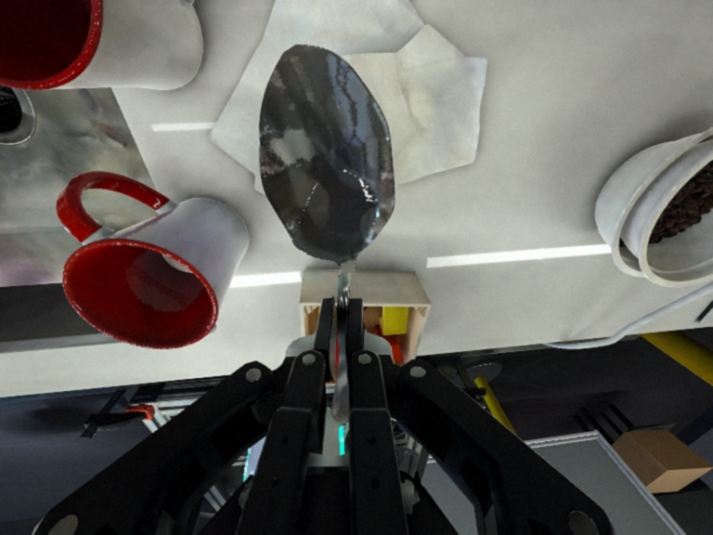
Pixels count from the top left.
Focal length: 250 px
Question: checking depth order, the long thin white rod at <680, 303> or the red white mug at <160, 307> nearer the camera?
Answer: The red white mug

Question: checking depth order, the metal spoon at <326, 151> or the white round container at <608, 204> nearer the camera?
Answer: The metal spoon

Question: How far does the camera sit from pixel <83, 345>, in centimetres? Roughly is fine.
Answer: 32 cm

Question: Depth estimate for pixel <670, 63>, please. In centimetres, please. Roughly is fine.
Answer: 22 cm

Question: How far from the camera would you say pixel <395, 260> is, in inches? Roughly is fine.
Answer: 12 in

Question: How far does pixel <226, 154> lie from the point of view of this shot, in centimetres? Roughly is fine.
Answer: 23 cm

